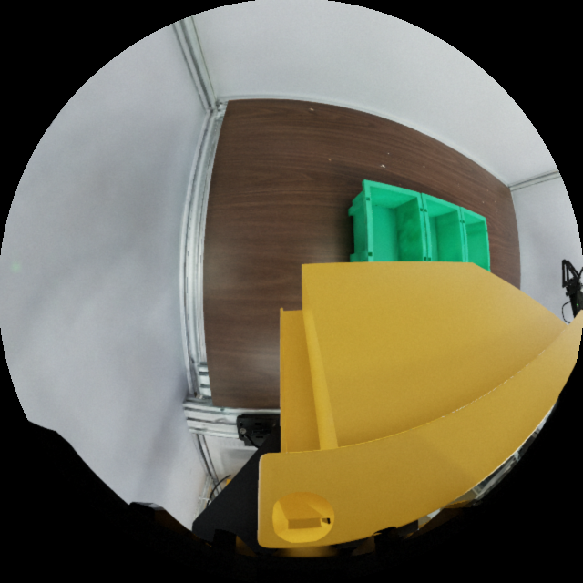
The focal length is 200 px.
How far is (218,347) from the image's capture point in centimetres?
35.0

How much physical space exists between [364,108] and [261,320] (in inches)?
23.66

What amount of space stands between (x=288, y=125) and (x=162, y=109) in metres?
0.259

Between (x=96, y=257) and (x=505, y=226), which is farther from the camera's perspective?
(x=505, y=226)

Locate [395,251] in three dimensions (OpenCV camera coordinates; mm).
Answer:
(211, -80, 366)

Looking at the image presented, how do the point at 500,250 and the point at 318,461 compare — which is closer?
the point at 318,461

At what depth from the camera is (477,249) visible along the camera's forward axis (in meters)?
0.343

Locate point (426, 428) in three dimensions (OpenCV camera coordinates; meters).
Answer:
(0.013, 0.013, 0.013)

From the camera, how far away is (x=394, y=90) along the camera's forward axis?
0.269m

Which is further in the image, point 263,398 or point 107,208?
point 263,398

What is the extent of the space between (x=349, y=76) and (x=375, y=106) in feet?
0.409

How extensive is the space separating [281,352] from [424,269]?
6.7cm

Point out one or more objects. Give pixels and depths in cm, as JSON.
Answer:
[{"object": "yellow bin", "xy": [416, 355], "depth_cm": 3.2}, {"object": "green bin", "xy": [450, 221], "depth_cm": 32.3}]

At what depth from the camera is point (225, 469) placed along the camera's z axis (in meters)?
0.368

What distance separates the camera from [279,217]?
0.345 metres

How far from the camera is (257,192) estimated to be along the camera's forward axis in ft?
1.111

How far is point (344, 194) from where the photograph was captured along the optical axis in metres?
0.353

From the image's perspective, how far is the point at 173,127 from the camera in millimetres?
246
